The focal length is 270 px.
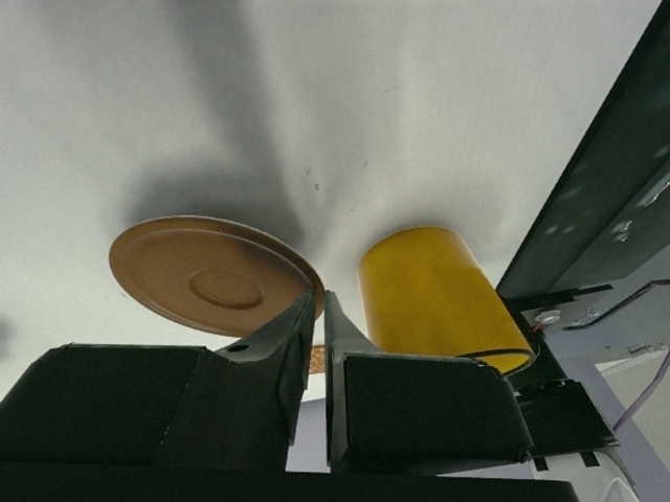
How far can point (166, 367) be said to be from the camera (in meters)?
0.03

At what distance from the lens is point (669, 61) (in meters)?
0.12

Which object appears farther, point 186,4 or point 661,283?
point 661,283

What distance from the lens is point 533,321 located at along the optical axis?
0.31 m

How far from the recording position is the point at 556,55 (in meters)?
0.11

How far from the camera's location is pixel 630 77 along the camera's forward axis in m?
0.12

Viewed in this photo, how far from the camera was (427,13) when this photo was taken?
9.3 centimetres

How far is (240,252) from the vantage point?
0.13m

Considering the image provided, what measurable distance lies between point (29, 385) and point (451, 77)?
0.471 feet

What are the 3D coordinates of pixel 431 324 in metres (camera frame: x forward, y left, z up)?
(0.136, -0.049, -0.037)

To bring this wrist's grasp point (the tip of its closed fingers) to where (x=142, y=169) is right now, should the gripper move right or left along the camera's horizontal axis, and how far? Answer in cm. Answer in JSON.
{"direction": "left", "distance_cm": 8.1}

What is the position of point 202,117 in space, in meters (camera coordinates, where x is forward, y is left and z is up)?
(0.110, 0.054, 0.055)

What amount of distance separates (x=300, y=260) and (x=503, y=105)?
117 millimetres

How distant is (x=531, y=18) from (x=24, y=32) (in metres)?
0.17

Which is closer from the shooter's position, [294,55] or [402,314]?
[294,55]

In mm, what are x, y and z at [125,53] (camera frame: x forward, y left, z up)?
(91, 71, 67)

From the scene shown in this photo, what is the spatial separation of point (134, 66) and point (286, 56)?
2.09 inches

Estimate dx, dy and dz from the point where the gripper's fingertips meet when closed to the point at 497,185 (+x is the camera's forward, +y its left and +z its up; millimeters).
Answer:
(20, -106, 57)

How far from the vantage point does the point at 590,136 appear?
0.14 meters

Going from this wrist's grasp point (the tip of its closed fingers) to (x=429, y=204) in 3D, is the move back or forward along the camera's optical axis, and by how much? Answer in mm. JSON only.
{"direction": "forward", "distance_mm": 25}

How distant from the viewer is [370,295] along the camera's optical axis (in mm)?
174

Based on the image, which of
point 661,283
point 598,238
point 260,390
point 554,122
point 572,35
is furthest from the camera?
point 661,283

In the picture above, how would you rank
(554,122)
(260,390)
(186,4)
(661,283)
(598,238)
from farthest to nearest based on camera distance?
(661,283) > (598,238) > (554,122) > (186,4) > (260,390)

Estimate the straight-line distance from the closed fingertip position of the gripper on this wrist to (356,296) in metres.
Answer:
0.11

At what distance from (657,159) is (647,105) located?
0.171ft

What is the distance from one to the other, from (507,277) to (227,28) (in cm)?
27.6

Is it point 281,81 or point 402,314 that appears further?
point 402,314
